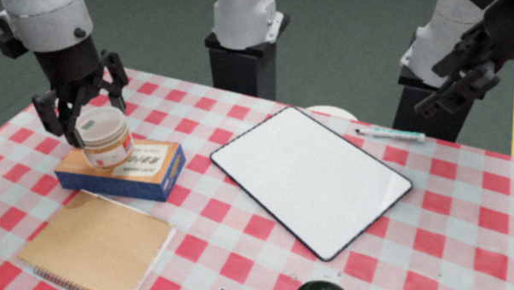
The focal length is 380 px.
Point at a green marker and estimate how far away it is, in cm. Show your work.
Location: (389, 134)
Endpoints: (355, 130), (424, 137)
Apparent span = sqrt((424 - 355)^2 + (137 - 130)^2) = 69 px
Real span ≈ 12.6 cm
Distance = focal length * real span / apparent span = 380 * 12.6 / 69 = 69.4 cm
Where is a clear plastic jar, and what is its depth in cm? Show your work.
Location: (109, 154)
Endpoints: (88, 163), (133, 141)
Apparent span = sqrt((133 - 88)^2 + (163 - 141)^2) = 50 px
Real span ≈ 7.8 cm
Distance = focal length * real span / apparent span = 380 * 7.8 / 50 = 59.3 cm
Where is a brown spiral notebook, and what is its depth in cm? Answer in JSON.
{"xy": [108, 234], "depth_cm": 62.1}
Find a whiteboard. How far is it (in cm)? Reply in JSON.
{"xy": [347, 202], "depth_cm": 63.5}
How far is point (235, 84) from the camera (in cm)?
106.8
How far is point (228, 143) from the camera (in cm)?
75.4
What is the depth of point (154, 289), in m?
0.562
